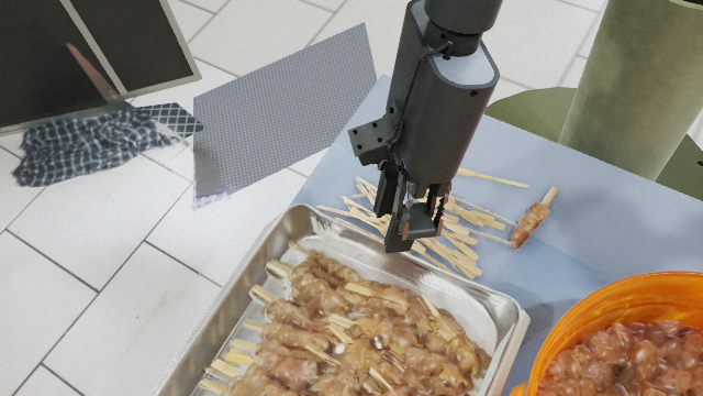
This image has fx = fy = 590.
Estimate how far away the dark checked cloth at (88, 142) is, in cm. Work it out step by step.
Physical span: about 53.4 cm
Endpoints: (20, 162), (189, 113)
Apparent span = sqrt((189 - 20)^2 + (162 - 113)^2) = 176 px
Distance from the camera = focal length * physical span / apparent span = 590 * 53.4 / 176 = 179.0 cm
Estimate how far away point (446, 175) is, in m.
0.423
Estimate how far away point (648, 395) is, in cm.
56.2
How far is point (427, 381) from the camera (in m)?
0.618
